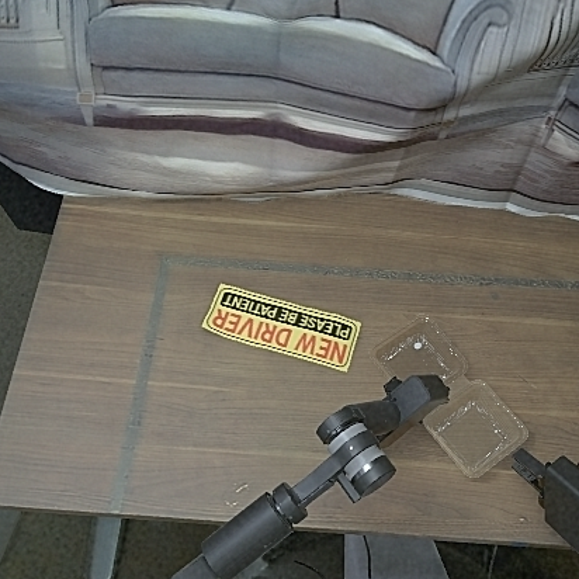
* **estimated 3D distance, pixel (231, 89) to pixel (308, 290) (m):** 0.39
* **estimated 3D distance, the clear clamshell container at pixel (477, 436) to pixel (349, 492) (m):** 0.42
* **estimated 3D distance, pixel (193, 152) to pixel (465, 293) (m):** 0.56
